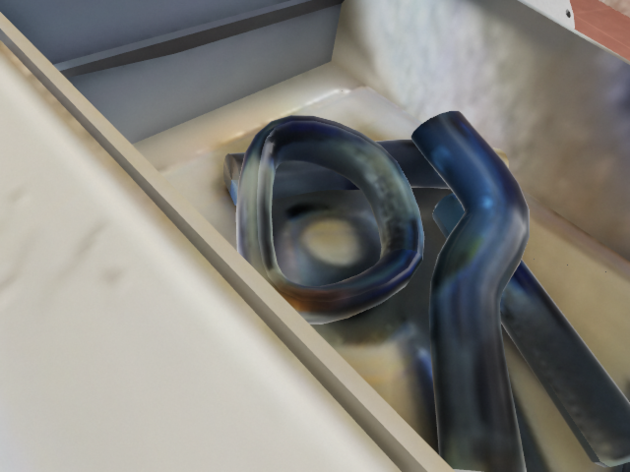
<question>What's the z-distance of the dark glossy ring at (372, 287) from the camera, in meters? Number only.</question>
<answer>0.108</answer>
<question>Of the dark straight bar at (544, 326) and point (104, 436), is the latter farther from the camera? (Y/N)</question>
<answer>N.</answer>
<question>closer one? point (550, 457) / point (350, 450)</question>
<answer>point (350, 450)</answer>
